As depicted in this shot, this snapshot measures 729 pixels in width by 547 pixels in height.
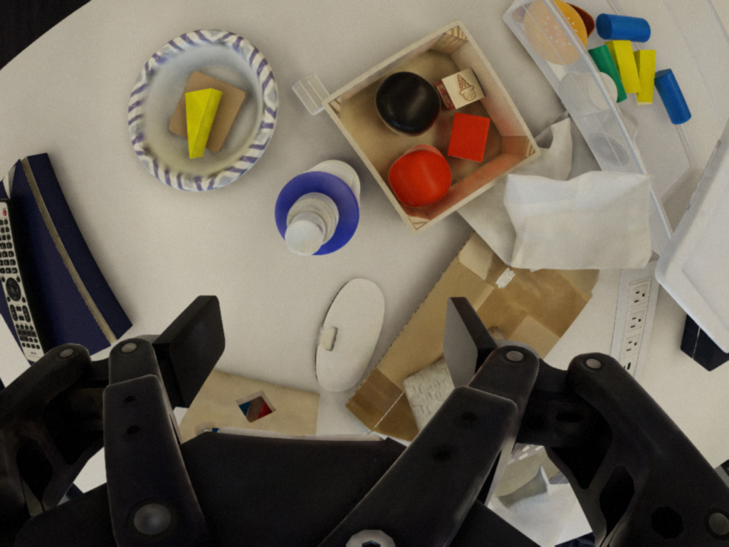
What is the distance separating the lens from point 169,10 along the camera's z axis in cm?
27.0

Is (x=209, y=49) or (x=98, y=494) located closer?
(x=98, y=494)

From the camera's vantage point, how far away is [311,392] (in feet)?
1.38

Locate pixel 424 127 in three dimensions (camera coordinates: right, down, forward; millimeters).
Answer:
(49, -120, 284)

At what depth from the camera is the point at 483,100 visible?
30.4 cm

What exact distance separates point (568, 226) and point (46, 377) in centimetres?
31.5

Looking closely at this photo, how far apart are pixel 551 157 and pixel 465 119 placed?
3.62 inches

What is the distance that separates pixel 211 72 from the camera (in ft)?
0.97

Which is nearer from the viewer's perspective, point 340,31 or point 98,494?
point 98,494

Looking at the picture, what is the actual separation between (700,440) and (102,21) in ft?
4.19

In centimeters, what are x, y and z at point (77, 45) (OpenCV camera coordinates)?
(-32.4, -25.7, 26.9)

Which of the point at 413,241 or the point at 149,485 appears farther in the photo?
the point at 413,241

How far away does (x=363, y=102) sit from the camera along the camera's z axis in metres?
0.31

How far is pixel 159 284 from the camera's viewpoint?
371 millimetres

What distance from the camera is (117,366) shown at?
6.8 centimetres

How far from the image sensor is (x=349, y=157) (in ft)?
1.09

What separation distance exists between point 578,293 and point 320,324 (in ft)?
0.90
